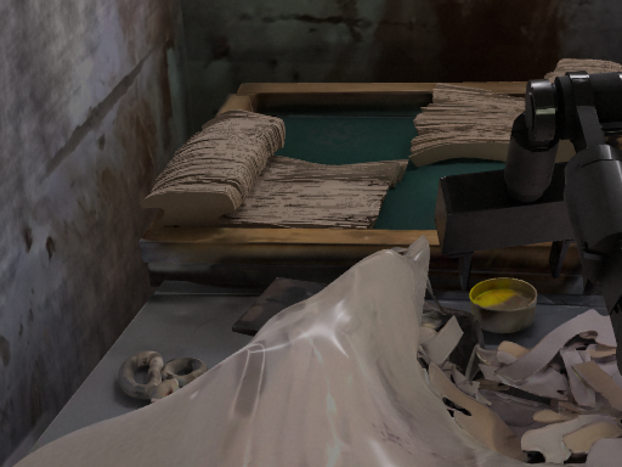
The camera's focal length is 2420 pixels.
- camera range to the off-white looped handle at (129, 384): 8 ft.
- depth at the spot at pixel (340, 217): 9 ft.
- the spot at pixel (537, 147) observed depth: 8 ft.
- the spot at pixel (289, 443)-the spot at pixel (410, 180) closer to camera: The spot at pixel (289, 443).
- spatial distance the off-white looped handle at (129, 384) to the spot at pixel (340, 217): 1 ft.
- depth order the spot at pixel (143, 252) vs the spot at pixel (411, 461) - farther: The spot at pixel (143, 252).
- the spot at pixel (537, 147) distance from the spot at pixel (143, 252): 2 ft.
